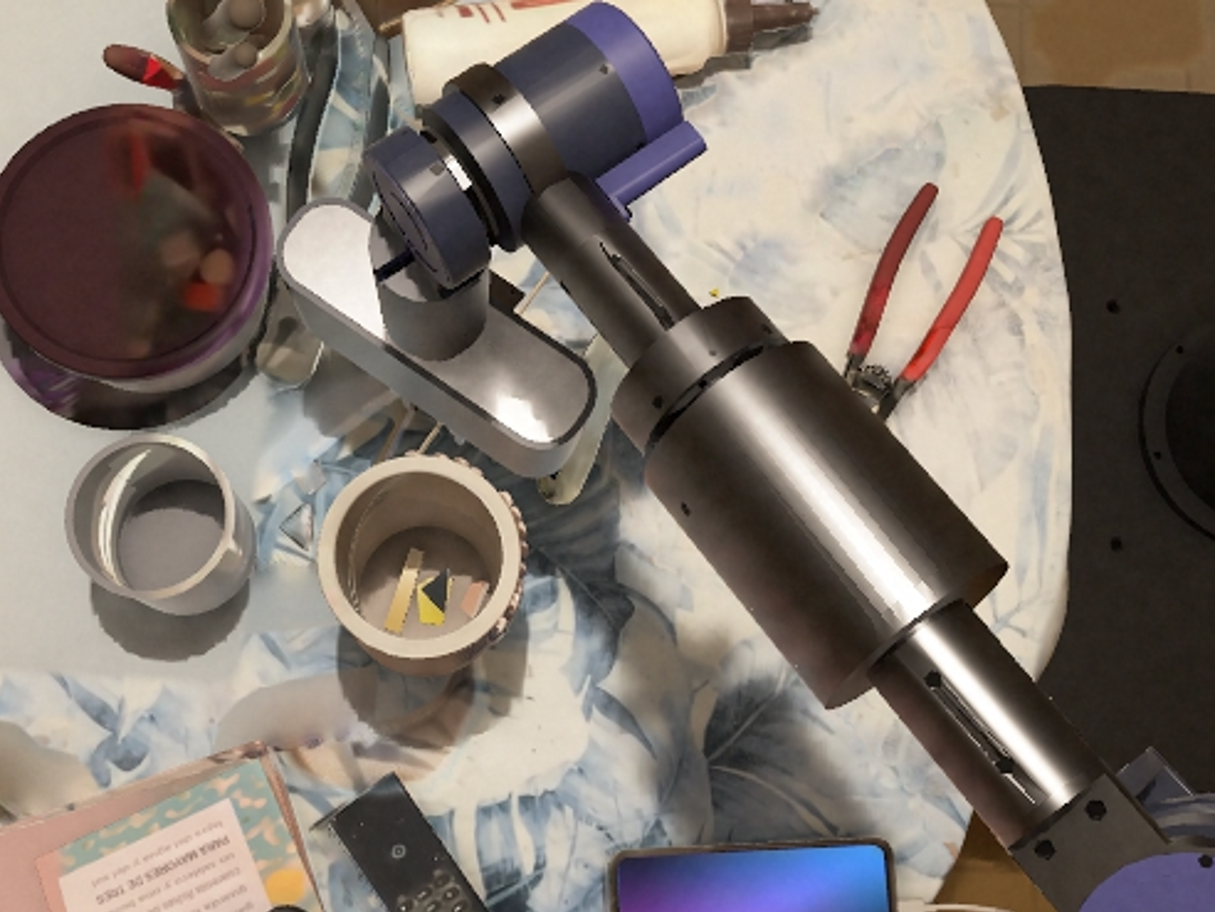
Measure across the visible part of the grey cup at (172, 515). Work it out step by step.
Real size ~ 7.8 cm
Edge pixels: (103, 585), (219, 469)
Apparent size = sqrt((219 - 103)**2 + (585 - 469)**2) = 164 px
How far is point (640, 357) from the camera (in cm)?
48.2
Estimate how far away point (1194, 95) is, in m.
1.265
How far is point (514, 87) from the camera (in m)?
0.515
